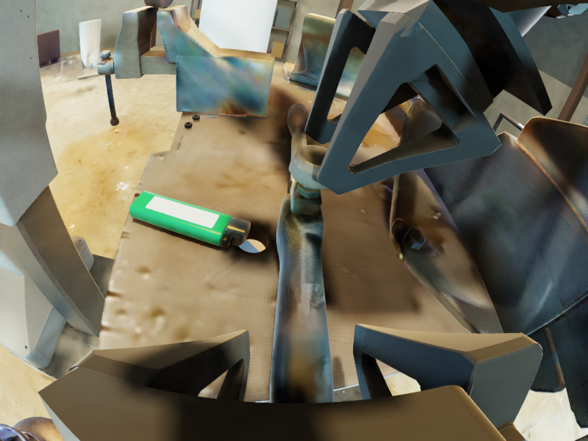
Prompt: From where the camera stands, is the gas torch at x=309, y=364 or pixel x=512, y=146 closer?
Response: The gas torch at x=309, y=364

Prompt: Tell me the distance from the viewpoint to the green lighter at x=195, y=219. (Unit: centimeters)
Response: Roughly 16.2 centimeters

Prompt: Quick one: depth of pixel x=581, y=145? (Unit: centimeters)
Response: Roughly 9.2 centimeters

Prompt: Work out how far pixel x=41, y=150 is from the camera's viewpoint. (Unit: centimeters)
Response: Roughly 34.2 centimeters

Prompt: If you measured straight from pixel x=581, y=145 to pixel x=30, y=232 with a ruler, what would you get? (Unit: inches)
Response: Roughly 29.1 inches

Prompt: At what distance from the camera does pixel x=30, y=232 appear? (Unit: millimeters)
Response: Roughly 355 millimeters

